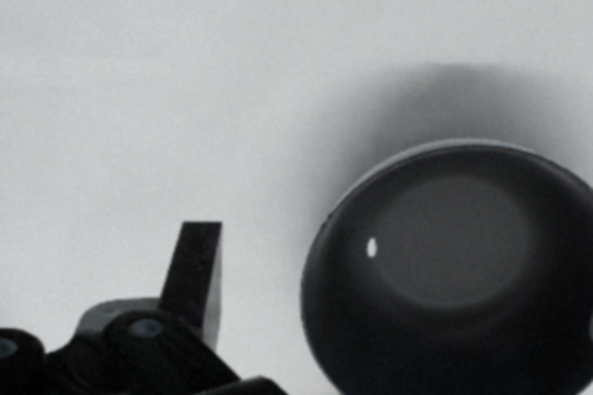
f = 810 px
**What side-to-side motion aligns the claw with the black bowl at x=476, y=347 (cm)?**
9.4 right

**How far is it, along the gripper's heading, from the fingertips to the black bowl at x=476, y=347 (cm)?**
27.3

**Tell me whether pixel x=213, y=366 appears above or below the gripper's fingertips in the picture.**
below

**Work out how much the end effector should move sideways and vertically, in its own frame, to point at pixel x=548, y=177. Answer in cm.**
11.9 right; 7.9 down

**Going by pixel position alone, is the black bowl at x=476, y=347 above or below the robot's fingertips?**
below

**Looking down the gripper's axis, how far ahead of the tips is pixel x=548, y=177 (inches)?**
10.3

